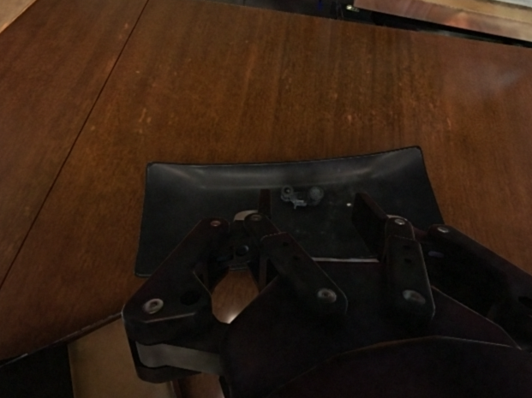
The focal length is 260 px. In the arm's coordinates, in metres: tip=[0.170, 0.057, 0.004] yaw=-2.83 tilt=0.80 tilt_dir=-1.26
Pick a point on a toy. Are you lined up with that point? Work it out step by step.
Toy: at (317, 195)
Spot straight below the gripper: (297, 228)
Error right in the image ≈ 0.014 m
Error up in the image ≈ 0.024 m
Image right, in the arm's axes = (cos(yaw), sin(yaw)) = (cos(-2.83), sin(-2.83)) = (-0.952, -0.307)
Image up, in the arm's axes = (-sin(yaw), cos(yaw)) = (0.307, -0.952)
Move = error right × image right + error up × image up = 0.014 × (-0.952, -0.307) + 0.024 × (0.307, -0.952) = (-0.006, -0.027) m
Target = tip + move = (0.170, 0.057) + (-0.006, -0.027) = (0.164, 0.030) m
Length of the move = √((-0.006)² + (-0.027)²) = 0.028 m
Lined up (within 0.02 m)? 0.028 ≥ 0.02, so no
